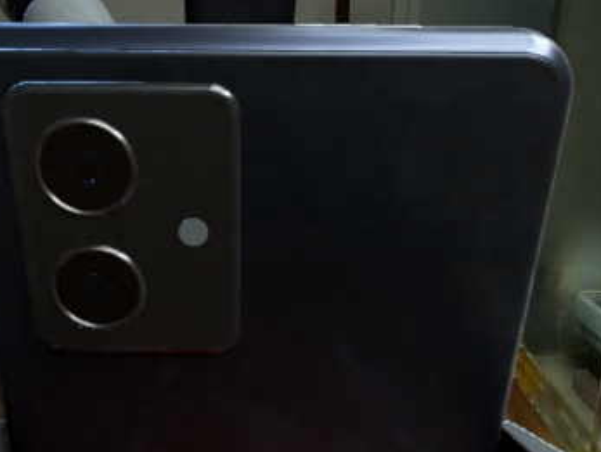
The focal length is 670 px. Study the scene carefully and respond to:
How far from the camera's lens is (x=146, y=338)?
9.2 centimetres

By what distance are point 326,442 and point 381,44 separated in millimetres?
59

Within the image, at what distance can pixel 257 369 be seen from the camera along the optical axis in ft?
0.316

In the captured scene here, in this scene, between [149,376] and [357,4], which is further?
[357,4]

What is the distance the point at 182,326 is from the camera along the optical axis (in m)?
0.091

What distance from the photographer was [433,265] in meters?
0.091

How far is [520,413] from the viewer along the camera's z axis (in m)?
0.423

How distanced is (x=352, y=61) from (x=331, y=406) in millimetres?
50

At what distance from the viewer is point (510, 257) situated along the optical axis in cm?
9.1

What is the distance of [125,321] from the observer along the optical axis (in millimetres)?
90

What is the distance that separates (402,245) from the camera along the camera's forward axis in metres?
0.090

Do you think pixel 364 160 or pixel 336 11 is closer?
pixel 364 160

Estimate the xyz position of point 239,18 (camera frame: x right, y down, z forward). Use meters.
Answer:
(-0.023, -0.077, 0.252)

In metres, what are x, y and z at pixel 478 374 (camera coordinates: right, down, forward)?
(0.026, 0.022, 0.099)

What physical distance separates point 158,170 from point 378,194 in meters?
0.028

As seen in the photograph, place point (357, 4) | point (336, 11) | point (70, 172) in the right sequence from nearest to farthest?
point (70, 172) < point (336, 11) < point (357, 4)
